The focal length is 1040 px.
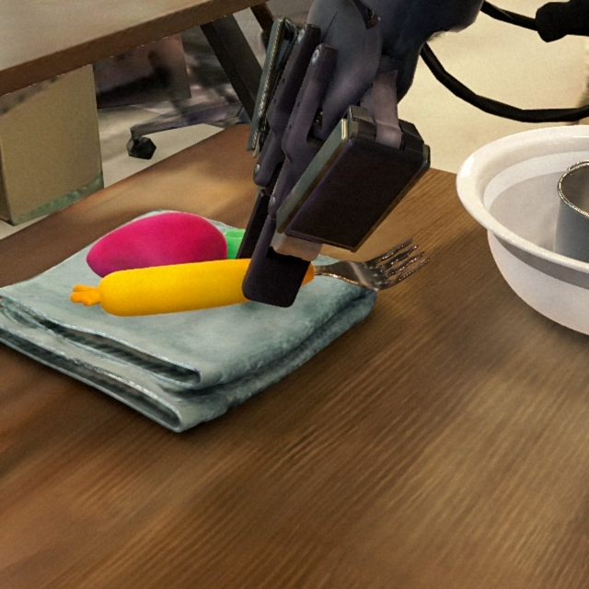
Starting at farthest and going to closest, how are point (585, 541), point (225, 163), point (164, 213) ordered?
point (225, 163)
point (164, 213)
point (585, 541)

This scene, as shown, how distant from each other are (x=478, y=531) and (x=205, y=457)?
13.2 cm

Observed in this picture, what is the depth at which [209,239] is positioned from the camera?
0.566 meters

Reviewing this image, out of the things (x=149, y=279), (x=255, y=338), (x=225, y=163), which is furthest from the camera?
(x=225, y=163)

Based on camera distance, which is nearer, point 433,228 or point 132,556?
point 132,556

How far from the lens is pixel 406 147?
13.58 inches

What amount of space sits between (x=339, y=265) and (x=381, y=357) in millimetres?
135

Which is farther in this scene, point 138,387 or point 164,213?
point 164,213

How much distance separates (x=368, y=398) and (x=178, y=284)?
0.156m

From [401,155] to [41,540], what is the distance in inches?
9.14

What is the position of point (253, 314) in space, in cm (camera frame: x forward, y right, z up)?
(56.5, -2.2, -1.1)

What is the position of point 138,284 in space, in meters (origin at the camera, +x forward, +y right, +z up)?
(0.416, -0.062, 0.004)

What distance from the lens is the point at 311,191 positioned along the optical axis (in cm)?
36.1

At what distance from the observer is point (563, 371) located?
55.9 cm

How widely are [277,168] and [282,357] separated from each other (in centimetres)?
16.0

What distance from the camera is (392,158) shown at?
0.344m

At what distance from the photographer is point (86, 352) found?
0.548m

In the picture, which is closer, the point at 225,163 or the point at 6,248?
the point at 6,248

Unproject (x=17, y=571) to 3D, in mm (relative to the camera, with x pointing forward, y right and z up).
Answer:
(431, -115, -115)

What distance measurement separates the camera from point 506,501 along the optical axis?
468mm

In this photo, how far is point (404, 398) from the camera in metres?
0.538

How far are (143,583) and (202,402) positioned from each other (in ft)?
0.357

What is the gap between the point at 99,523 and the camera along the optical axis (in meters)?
0.456
